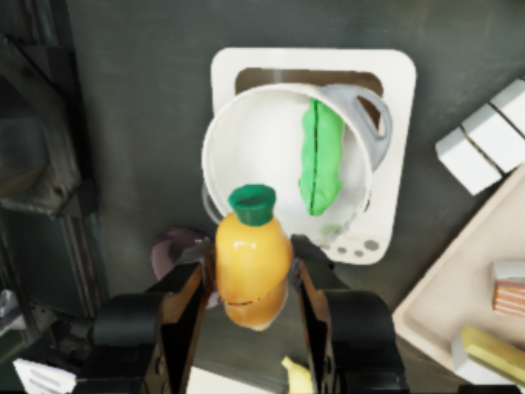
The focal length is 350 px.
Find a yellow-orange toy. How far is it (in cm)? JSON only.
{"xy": [253, 243], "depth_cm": 14.9}
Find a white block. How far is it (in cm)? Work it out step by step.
Position in the image: (453, 146)
Edge pixels: (444, 137), (489, 185)
Apparent size = sqrt((489 - 444)^2 + (185 - 137)^2) = 66 px
Actual size: about 4.9 cm
Depth = focal length * actual size / apparent size = 350 * 4.9 / 66 = 26.0 cm
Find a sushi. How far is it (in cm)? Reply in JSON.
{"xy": [519, 297], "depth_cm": 26.4}
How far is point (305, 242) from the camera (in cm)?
17.0
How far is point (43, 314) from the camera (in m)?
0.583
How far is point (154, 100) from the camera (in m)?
0.355
